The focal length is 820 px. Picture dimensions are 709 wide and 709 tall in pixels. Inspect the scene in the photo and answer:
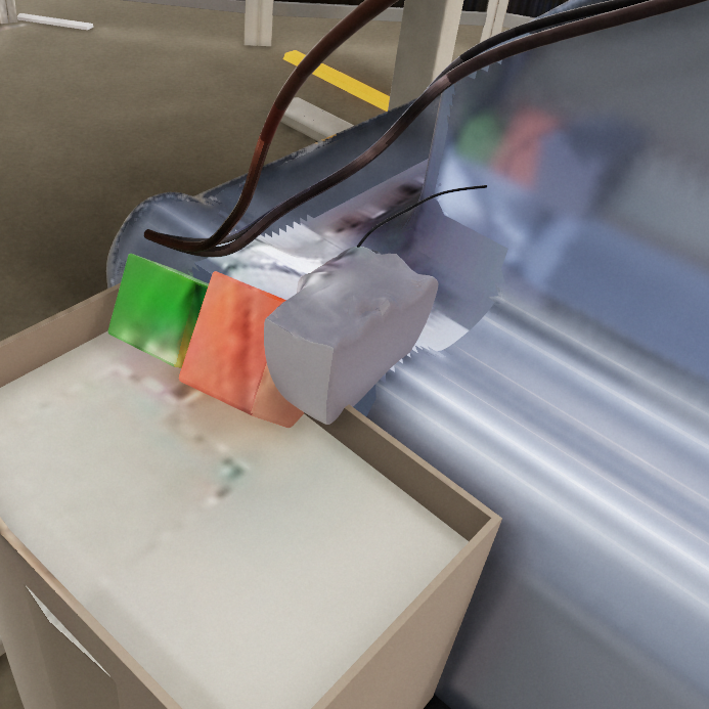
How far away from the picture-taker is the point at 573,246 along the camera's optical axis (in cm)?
54.2

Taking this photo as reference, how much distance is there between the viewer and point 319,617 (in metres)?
0.421

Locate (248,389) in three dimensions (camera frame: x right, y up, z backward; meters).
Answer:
(-0.062, -0.020, -0.475)

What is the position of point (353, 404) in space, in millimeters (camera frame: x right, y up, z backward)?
(-1, -31, -507)

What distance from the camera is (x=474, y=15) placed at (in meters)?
1.904

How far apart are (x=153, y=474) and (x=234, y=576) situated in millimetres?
84

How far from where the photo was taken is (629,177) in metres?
0.494

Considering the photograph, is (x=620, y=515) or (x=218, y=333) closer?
(x=620, y=515)

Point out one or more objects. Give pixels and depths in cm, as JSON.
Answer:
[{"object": "orange-red block", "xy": [242, 371], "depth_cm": 47.8}]

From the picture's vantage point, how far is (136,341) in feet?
1.715

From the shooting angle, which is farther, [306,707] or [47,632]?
[47,632]

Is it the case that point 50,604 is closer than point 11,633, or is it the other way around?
point 50,604

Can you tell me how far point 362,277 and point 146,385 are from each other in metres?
0.163

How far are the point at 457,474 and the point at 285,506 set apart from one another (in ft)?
0.334

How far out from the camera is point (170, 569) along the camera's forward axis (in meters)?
0.431

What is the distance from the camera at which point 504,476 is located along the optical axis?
0.469 meters

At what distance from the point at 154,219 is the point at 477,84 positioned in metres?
0.252

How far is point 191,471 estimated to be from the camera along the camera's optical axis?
481 millimetres
